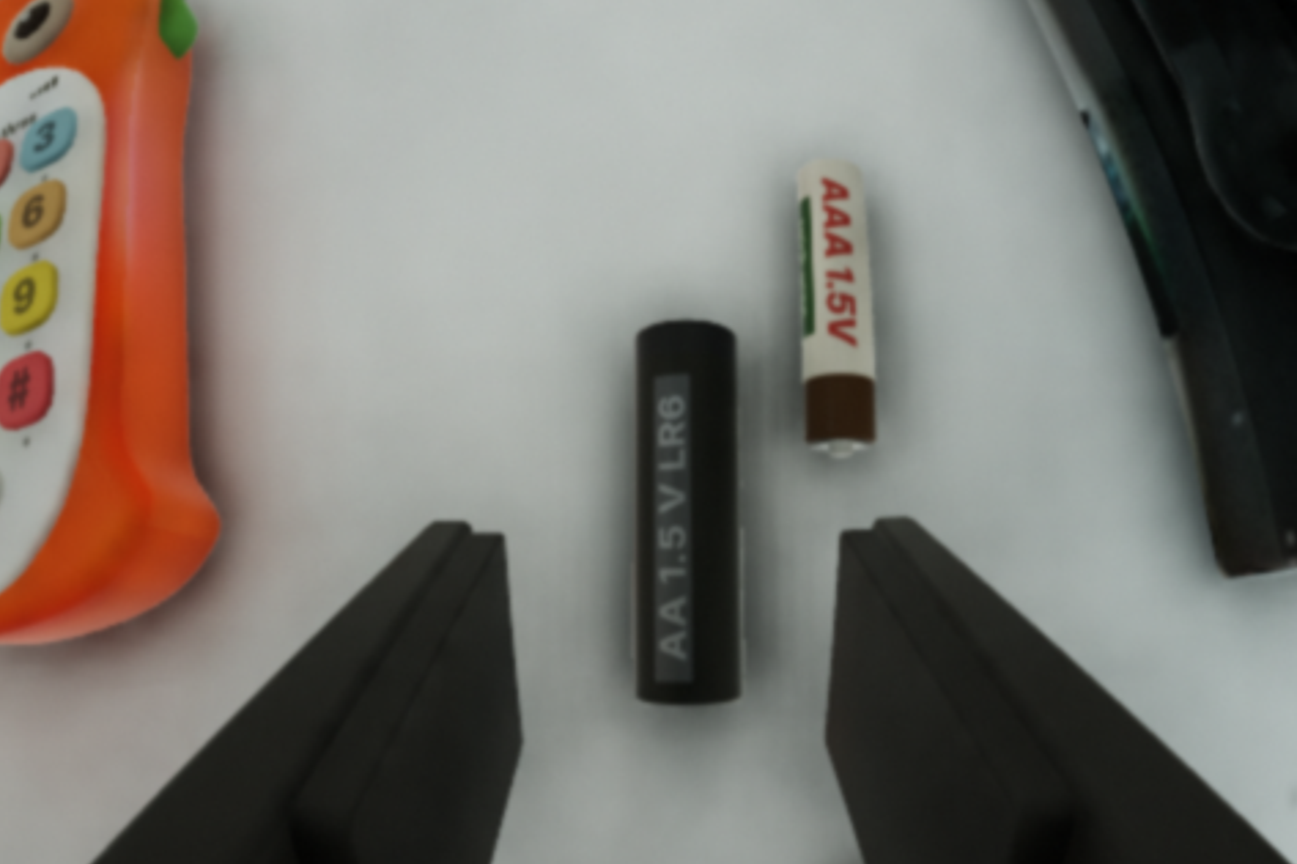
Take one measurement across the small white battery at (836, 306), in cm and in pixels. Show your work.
Real size: about 1.0 cm
Endpoints: (800, 308), (871, 306)
Size in pixels = sqrt((871 - 800)^2 + (308 - 306)^2) = 71 px
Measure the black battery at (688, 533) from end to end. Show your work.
Real size: about 4.8 cm
Endpoints: (688, 318), (688, 704)
Size in pixels = 704 - 318 = 386 px
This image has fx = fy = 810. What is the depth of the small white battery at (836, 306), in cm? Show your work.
Depth = focal length * real size / size in pixels = 810 * 1.0 / 71 = 11.4 cm
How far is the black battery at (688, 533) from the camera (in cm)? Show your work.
Depth = focal length * real size / size in pixels = 810 * 4.8 / 386 = 10.1 cm
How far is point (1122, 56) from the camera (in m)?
0.113
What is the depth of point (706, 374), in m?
0.103
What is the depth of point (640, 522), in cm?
10.1
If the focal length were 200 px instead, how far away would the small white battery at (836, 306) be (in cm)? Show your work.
Depth = focal length * real size / size in pixels = 200 * 1.0 / 71 = 2.8 cm
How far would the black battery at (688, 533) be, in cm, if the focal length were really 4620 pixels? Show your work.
Depth = focal length * real size / size in pixels = 4620 * 4.8 / 386 = 57.5 cm
